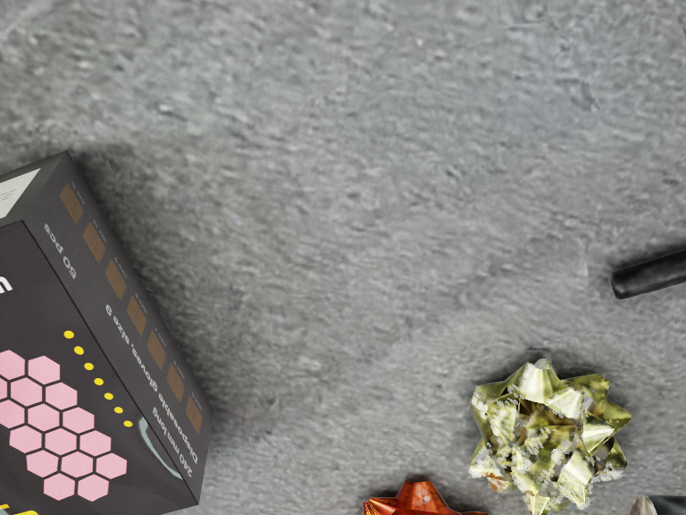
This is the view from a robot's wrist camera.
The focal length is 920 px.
**Question:** Is the camera more than 78 centimeters away from the gold bow near x=560, y=442? Write 1 for yes and 0 for no.
**Answer:** 0

**Question:** So how far is the gold bow near x=560, y=442 from point x=64, y=164? Measure in cm. Digits only.
**Answer:** 22.1

**Question:** What's the z-distance of point x=207, y=75 from the camera? Measure in cm. Digits only.
**Answer:** 32.8

**Question:** How far into the scene is point x=321, y=284, counting from the camera? Measure in cm. Digits only.
**Answer:** 36.9

